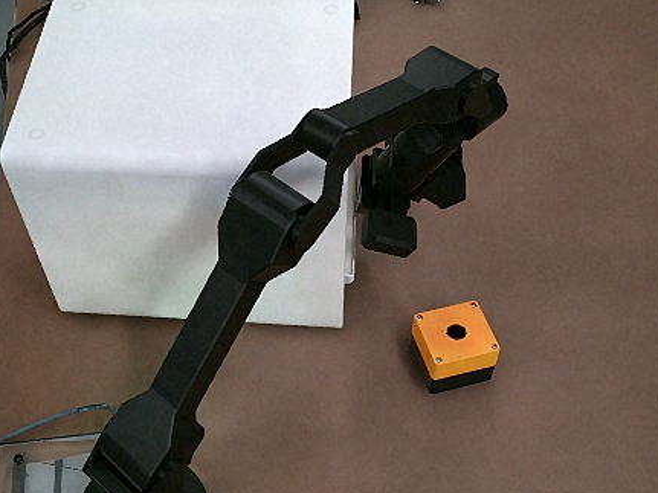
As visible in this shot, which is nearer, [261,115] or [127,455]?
[127,455]

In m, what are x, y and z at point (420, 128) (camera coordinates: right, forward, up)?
(0.094, 0.941, 0.121)

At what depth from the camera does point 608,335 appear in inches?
43.76

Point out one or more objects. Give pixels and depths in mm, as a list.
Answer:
- orange block [441, 348]: 1017 mm

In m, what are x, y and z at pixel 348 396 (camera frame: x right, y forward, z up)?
(0.023, 1.050, -0.173)

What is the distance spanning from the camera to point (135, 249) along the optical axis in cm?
99.5

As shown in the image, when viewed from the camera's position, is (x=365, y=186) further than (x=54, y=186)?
Yes

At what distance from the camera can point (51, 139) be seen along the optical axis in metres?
0.901

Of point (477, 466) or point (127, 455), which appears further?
point (477, 466)

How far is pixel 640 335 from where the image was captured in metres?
1.112

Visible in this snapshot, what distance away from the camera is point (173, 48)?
98.7 centimetres

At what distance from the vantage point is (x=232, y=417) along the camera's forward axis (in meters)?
1.029

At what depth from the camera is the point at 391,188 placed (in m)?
1.036

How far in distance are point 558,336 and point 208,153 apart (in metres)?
0.495

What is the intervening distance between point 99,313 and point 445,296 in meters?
0.432

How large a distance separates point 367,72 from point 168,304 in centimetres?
54.9

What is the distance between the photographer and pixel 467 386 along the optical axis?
106.1 cm

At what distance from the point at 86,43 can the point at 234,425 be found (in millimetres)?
457
